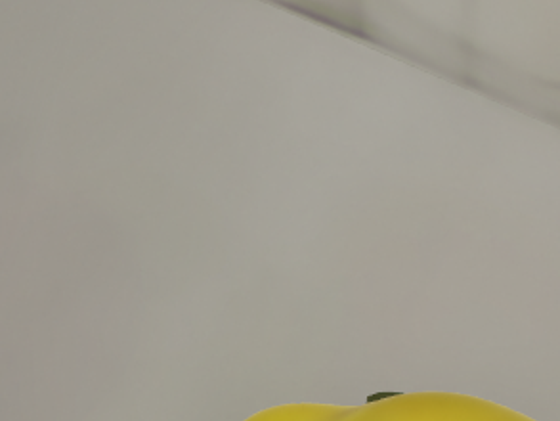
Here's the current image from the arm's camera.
Query: Find the depth of the point at 224,106.
Result: roughly 310 millimetres
Query: Find the depth of the point at 224,207.
Result: roughly 290 millimetres
Query: Find the depth of the point at 213,351.
Result: roughly 264 millimetres
Query: Find the depth of the point at 14,152.
Result: roughly 309 millimetres
Query: Find the depth of the point at 511,322.
Result: roughly 259 millimetres
